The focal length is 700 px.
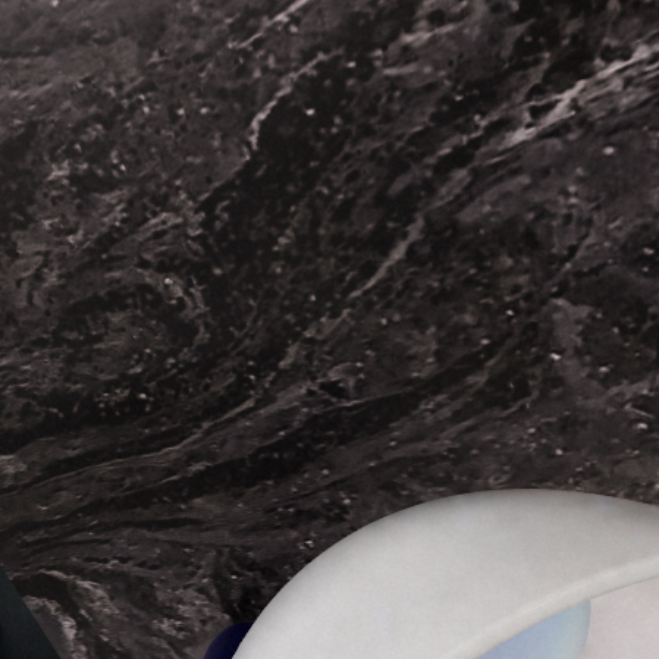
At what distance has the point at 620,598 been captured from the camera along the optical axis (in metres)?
0.15

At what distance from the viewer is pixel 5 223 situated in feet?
0.80

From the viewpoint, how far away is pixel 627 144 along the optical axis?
0.671 ft

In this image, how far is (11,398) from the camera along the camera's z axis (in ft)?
0.90

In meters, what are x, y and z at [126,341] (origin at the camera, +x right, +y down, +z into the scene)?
(-0.076, 0.006, 0.252)

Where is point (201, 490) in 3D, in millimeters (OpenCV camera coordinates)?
(-53, 67, 273)

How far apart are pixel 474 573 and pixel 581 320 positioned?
0.478 feet

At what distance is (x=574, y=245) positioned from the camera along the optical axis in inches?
8.48

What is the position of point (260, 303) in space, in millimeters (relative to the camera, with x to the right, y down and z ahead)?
(-25, -7, 237)

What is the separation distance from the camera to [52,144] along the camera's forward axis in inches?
9.00

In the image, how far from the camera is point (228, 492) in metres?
0.27

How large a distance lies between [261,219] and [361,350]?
2.08 inches

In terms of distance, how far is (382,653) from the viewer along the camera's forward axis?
0.08 metres

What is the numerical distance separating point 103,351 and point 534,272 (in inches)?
5.81

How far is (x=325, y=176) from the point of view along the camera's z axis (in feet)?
0.72

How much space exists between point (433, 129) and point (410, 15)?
28 millimetres
